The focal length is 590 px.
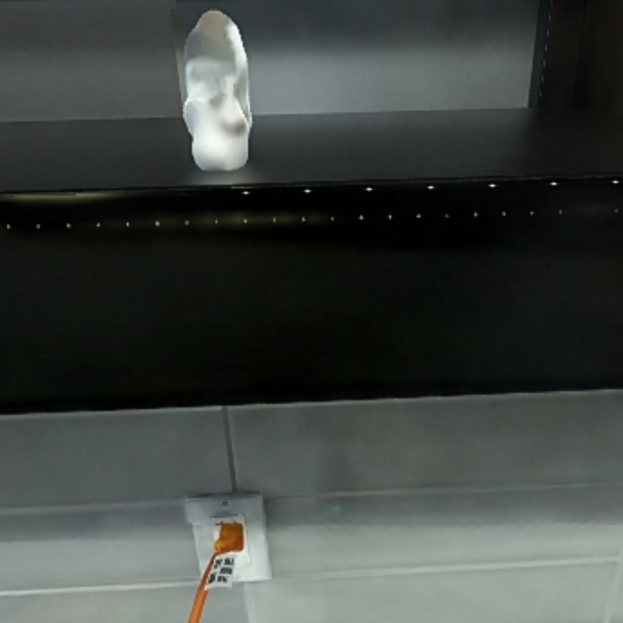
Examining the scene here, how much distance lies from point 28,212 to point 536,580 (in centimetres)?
64.6

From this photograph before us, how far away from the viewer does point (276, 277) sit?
135 millimetres

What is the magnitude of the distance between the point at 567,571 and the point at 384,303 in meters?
0.603

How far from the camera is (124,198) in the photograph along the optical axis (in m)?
0.128

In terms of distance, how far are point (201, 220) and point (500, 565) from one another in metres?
0.595

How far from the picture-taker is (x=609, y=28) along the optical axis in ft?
1.208

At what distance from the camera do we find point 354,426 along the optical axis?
53.5cm

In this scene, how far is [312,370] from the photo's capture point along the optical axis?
0.144 metres

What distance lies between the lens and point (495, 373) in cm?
14.4

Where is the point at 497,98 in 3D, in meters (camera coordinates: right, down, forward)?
(0.135, -0.150, 0.441)

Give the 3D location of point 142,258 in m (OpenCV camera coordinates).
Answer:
(-0.036, -0.010, 0.133)

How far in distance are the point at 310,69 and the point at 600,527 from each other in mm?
514

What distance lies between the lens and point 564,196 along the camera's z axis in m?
0.128

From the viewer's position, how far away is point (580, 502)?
1.863 ft

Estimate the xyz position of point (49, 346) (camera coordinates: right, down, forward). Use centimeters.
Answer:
(-6.0, 0.9, 14.1)

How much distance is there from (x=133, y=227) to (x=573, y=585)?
0.660m

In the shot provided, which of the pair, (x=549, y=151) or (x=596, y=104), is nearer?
(x=549, y=151)

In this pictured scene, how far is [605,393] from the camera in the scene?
20.66 inches

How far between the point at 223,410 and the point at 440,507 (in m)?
0.238
